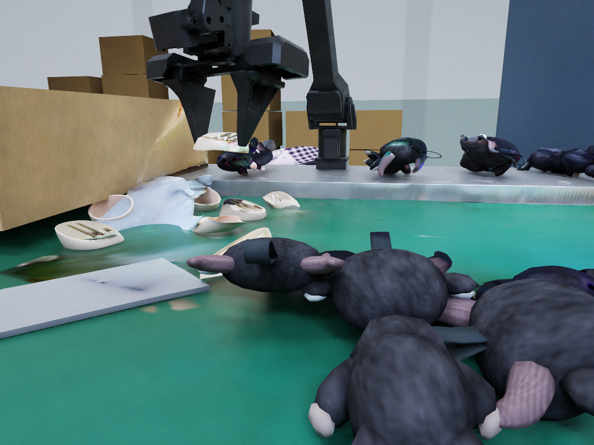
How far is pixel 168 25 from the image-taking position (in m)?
0.391

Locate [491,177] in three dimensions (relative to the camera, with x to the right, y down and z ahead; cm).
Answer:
(33.1, -7.7, 72.9)

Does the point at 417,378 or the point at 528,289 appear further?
the point at 528,289

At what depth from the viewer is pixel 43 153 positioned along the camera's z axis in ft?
1.494

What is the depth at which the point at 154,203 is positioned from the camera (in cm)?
56.6

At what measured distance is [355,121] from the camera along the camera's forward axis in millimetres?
828

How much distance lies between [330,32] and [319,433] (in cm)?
69.7

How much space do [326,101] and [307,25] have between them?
13.1 cm

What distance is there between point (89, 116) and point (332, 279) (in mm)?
426

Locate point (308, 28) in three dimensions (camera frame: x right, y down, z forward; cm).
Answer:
(1.9, -33.0, 72.6)

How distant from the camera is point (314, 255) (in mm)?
248

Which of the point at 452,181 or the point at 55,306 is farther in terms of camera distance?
the point at 452,181

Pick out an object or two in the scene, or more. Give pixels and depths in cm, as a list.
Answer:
- cream container (203, 145): 45.3 cm
- crumpled plastic bag (172, 203): 56.9 cm
- plush bull (408, 375): 15.3 cm
- light grey slab (156, 278): 34.5 cm

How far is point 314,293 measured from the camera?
0.808 ft

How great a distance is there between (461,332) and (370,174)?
590 millimetres

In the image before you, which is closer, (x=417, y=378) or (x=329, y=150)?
(x=417, y=378)

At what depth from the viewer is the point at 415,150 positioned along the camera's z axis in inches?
26.67

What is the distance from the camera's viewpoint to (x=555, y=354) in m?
0.180
